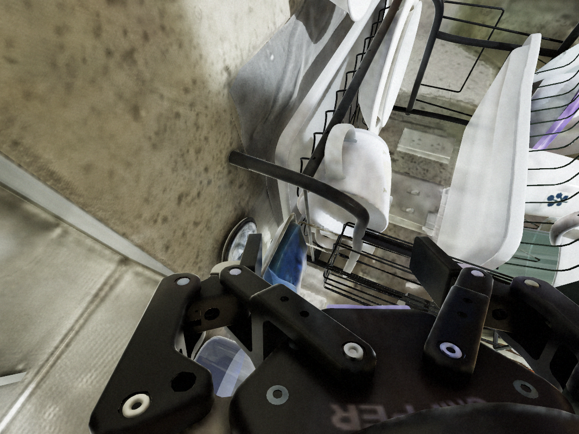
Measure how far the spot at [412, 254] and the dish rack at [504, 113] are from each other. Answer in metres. I get 0.316 m.
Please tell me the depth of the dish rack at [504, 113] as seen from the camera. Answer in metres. Looks like 0.346 m.
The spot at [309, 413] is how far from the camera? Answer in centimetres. Roughly 6.3 cm from the viewpoint.
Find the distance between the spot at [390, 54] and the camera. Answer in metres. Estimated at 0.364 m.
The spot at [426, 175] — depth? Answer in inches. 23.1 in or so.
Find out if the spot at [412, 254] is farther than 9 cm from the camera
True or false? True.
